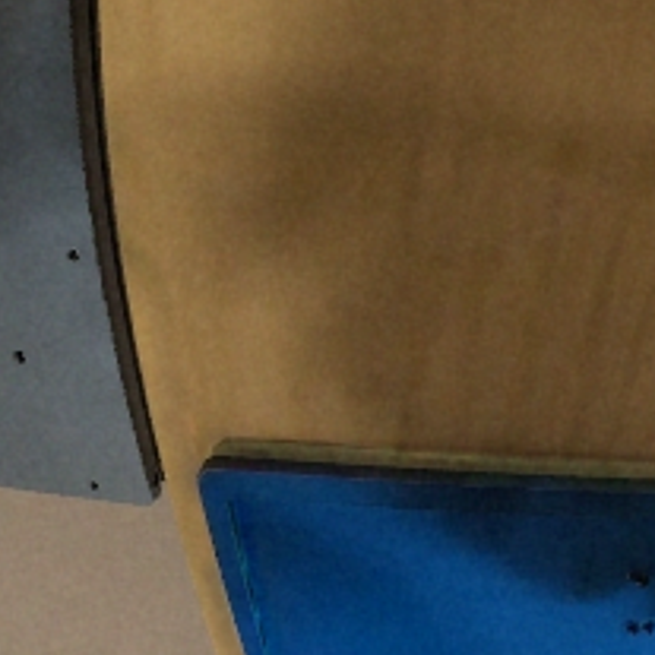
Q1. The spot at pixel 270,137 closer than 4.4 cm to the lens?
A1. Nope

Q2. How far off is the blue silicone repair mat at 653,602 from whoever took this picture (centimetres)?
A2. The camera is 9.6 cm from the blue silicone repair mat at 653,602.

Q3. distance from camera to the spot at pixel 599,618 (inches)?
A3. Maybe 3.9 in.

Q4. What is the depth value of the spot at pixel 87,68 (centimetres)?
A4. It's roughly 43.8 cm from the lens.

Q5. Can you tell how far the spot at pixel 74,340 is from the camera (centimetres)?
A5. 53.5 cm, roughly.

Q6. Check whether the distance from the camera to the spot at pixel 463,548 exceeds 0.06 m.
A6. Yep

